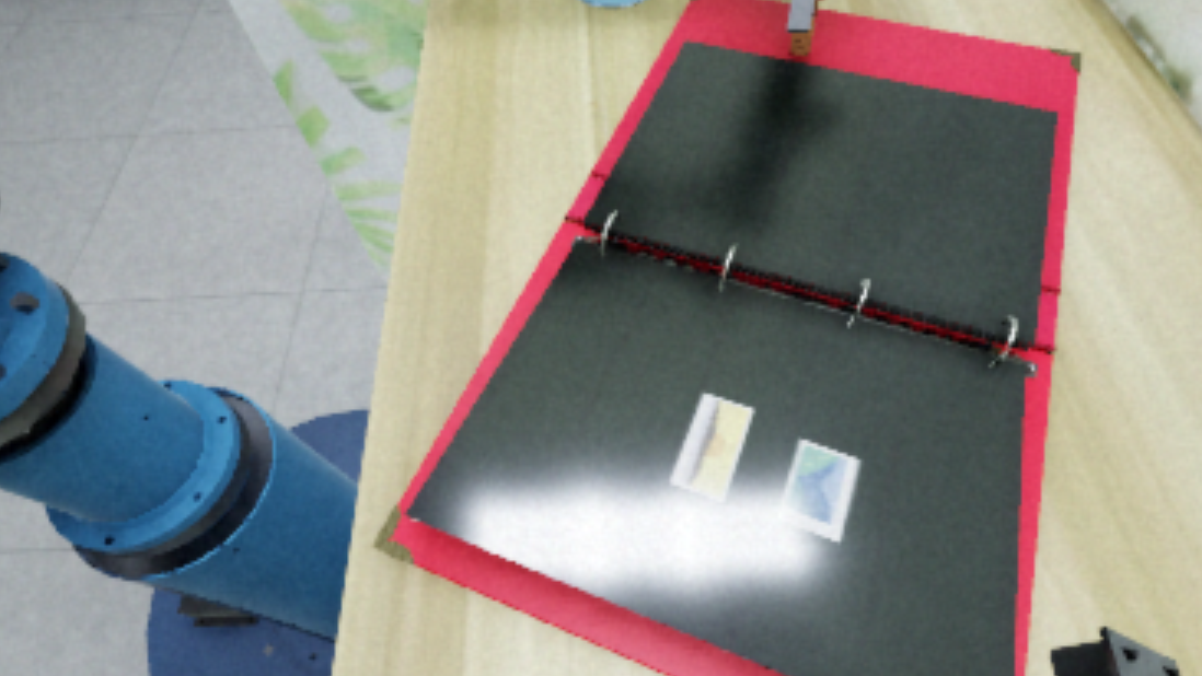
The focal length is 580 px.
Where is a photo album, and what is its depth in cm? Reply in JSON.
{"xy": [773, 480], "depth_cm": 29.6}
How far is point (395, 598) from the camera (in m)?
0.304
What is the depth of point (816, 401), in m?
0.321
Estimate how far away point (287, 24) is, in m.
0.739
